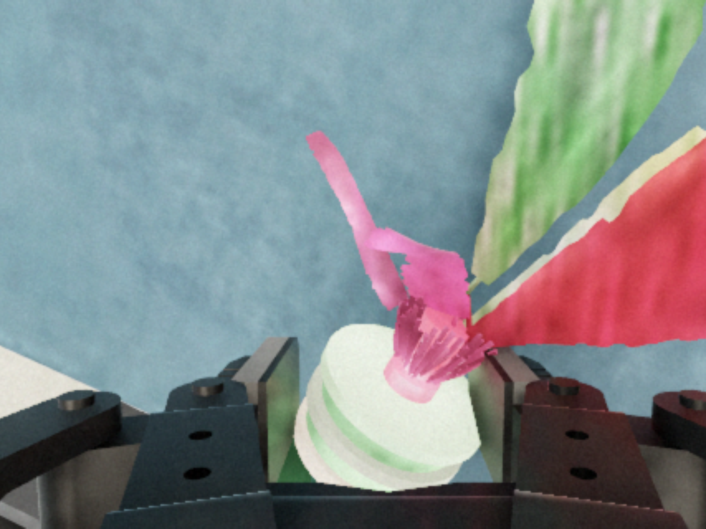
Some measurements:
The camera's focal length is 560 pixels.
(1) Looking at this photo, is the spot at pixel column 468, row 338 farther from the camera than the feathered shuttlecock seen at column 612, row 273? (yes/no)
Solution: yes
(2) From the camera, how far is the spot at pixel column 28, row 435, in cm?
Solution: It's roughly 8cm from the lens.
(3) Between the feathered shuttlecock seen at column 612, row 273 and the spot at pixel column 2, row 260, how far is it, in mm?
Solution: Looks like 252mm.
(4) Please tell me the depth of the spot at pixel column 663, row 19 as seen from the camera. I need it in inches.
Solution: Somewhere near 4in.
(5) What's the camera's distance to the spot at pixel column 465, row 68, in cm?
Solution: Roughly 18cm.
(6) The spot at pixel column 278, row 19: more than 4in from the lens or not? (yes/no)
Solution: yes
